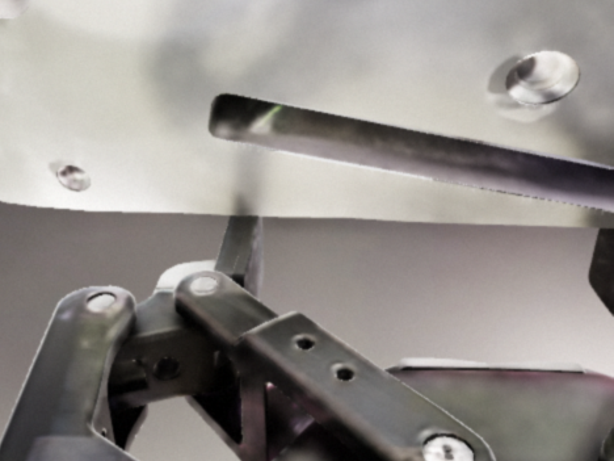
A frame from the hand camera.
Q: how far up or down should you move the gripper, in its own frame, to line up on the point at (591, 241)? I need it in inches. Format: JSON Count up as positive.
A: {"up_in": -0.4}
Q: How big is the sideways gap from the hand to the point at (270, 244), and which way? I need it in inches. Format: JSON Positive means left.
A: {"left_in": 1.7}
Q: From the fingertips, how far forward (along the gripper axis) is the point at (591, 241)? I need it in inches. Format: JSON
A: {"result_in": 0.3}
Q: sideways offset the point at (591, 241) vs gripper
I need it in inches. Format: JSON Use signs: + is left.
A: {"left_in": -2.0}
